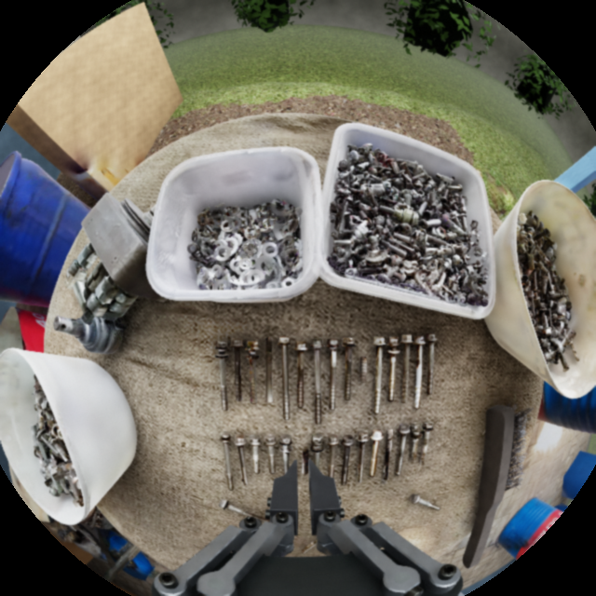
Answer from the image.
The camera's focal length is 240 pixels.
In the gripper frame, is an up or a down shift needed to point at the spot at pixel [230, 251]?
up
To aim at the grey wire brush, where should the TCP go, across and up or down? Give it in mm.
182 right and 29 down
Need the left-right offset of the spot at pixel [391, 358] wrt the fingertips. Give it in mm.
69 right
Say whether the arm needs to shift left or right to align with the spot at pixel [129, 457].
left
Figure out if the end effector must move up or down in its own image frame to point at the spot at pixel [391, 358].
up
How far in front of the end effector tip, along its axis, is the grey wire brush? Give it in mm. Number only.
5
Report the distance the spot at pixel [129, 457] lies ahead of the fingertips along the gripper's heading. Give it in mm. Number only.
6
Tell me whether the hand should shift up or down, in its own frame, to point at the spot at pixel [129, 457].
down
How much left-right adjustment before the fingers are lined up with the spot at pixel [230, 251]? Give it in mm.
53 left
